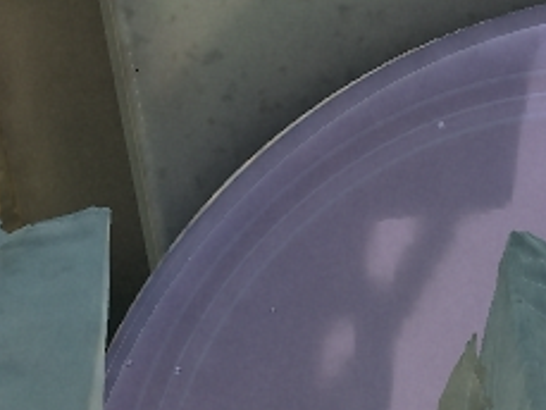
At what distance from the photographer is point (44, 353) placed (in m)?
0.11

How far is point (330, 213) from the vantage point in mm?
231

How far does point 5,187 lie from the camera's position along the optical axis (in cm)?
42.6

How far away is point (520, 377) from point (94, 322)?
0.04 metres

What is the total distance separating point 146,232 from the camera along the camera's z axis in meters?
0.23

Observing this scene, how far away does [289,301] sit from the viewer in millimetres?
233

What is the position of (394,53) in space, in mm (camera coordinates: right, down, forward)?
(22, -27, 233)

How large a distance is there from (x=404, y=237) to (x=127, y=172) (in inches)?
2.13

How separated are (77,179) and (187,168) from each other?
3.24 inches

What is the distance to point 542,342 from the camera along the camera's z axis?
0.12m

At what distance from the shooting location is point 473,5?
0.771ft

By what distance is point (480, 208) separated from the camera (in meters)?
0.24

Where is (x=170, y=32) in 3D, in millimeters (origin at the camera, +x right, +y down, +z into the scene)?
(-18, -30, 220)

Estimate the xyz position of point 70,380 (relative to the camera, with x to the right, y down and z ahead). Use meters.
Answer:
(-0.017, 0.014, 0.104)

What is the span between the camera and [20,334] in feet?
0.36
